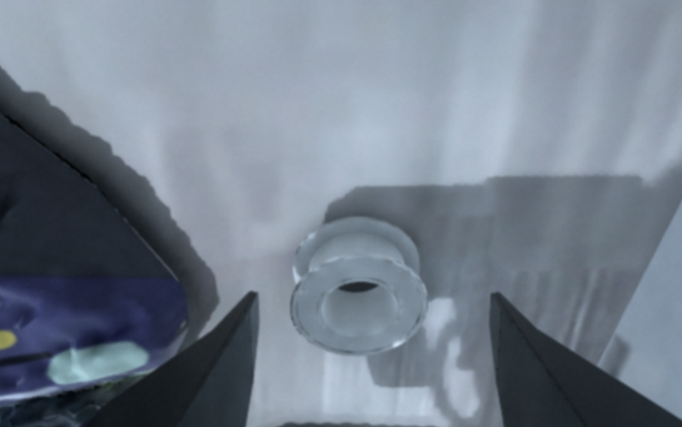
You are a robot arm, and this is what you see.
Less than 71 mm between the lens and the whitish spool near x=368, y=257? Nope
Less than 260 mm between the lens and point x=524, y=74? Yep
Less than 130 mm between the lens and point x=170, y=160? Nope
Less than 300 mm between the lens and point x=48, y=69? Yep
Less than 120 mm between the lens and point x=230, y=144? Nope
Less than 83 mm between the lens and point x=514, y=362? Nope
